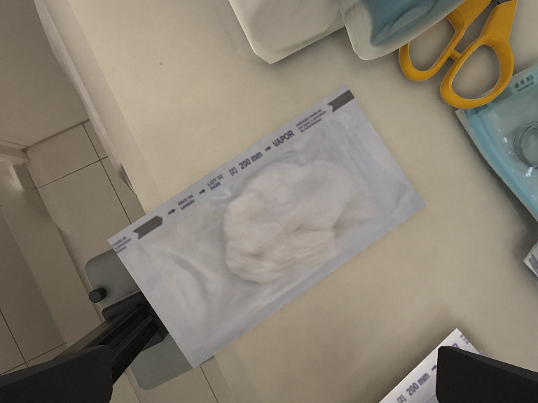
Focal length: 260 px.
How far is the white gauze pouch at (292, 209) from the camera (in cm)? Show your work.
Physical span ≈ 18.0 cm
Opposite edges: (150, 304), (387, 146)
Span in pixels = √((387 - 150)² + (304 - 146)²) = 285 px
Depth = focal length × physical span / span in pixels = 260 × 18.0 / 285 = 16.4 cm
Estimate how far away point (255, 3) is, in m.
0.112
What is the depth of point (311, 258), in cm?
16.3
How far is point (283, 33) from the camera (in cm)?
13.9
